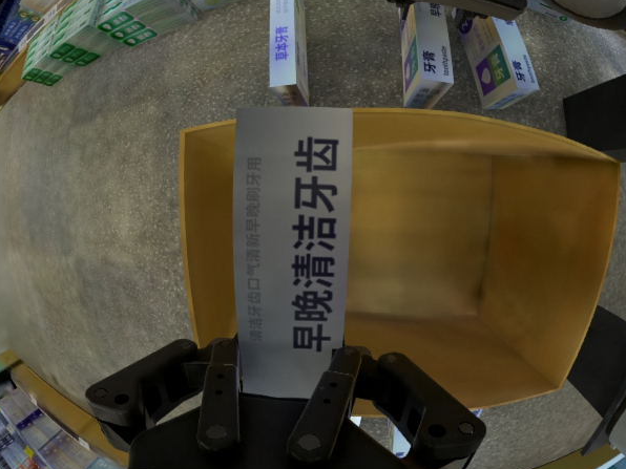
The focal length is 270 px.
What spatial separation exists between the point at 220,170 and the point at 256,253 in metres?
0.219

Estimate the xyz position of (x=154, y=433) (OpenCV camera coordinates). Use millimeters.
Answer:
(-48, 60, 56)

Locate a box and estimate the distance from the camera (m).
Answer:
(285,189), 0.109 m

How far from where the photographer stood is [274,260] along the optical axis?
11.3 cm

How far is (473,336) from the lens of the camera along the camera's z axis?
0.380m

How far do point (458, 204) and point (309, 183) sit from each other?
41.9cm

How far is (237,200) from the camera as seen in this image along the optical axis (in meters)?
0.110

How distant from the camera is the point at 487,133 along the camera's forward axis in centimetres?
22.9

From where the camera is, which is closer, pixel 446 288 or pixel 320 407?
pixel 320 407

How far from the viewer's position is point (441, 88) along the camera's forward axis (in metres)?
0.323

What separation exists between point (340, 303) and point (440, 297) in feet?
1.397

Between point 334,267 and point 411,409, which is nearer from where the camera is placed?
point 411,409

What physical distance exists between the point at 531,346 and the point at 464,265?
20.2 cm

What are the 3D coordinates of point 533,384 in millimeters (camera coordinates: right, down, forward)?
(285, 193, 228)

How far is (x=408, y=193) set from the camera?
1.463 ft

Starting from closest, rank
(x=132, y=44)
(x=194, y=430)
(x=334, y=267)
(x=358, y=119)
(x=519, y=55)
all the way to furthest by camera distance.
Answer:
(x=194, y=430), (x=334, y=267), (x=358, y=119), (x=519, y=55), (x=132, y=44)

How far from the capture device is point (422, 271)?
0.462 metres

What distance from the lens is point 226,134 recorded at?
0.251 metres
